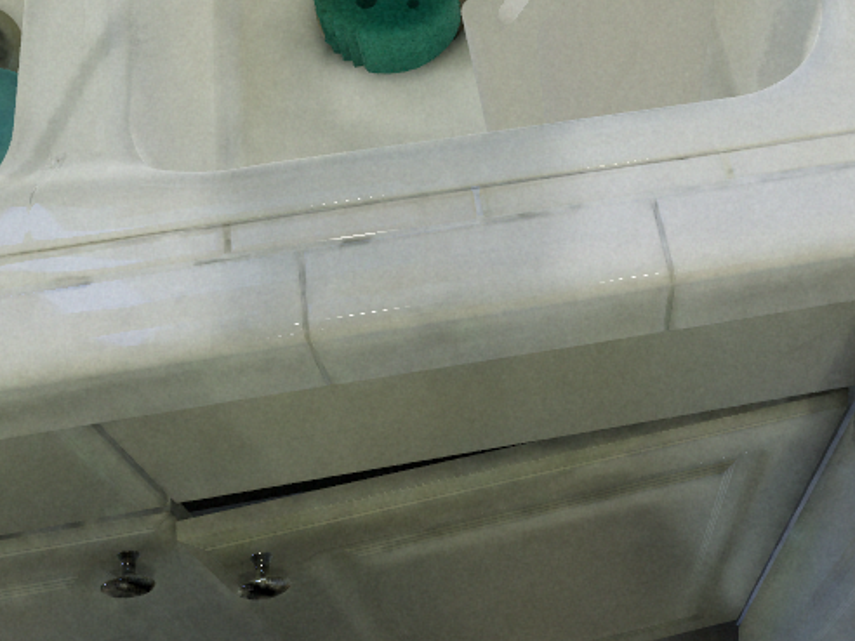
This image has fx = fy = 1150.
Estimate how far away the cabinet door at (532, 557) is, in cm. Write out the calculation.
True size: about 39.9 cm
Endpoints: (260, 618), (799, 498)
Size in pixels = sqrt((799 - 260)^2 + (618 - 498)^2) = 552 px
Depth = focal length * true size / size in pixels = 1150 * 39.9 / 552 = 83.1 cm
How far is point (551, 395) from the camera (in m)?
0.611
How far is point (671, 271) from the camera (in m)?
0.496
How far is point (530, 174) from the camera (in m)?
0.518
